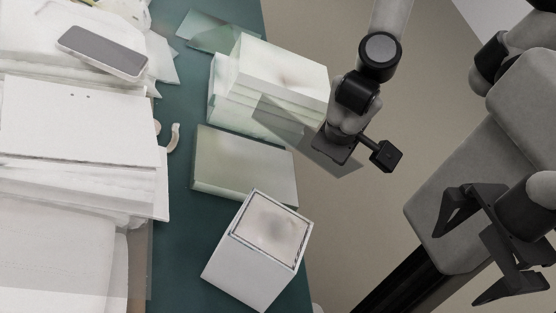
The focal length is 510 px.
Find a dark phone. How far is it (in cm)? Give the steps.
Location: (129, 60)
Edge pixels: (61, 35), (143, 71)
Size in the image = sqrt((143 - 61)**2 + (71 - 35)**2) = 90 px
Real size ~ 15.4 cm
Distance = focal length * real size / size in the image = 510 * 15.4 / 90 = 87.3 cm
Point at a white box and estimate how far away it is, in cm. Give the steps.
Location: (252, 248)
Edge pixels: (234, 297), (287, 207)
Size in the image = sqrt((287 - 234)**2 + (297 - 207)**2) = 104 px
Real size ~ 18.1 cm
Distance = focal length * real size / size in the image = 510 * 18.1 / 104 = 88.8 cm
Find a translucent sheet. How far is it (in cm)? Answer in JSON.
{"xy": [189, 24], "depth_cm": 145.2}
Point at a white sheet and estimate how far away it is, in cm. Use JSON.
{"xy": [40, 122], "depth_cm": 79.6}
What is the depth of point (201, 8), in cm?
155.6
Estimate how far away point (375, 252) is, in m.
2.311
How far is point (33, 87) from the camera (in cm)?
84.0
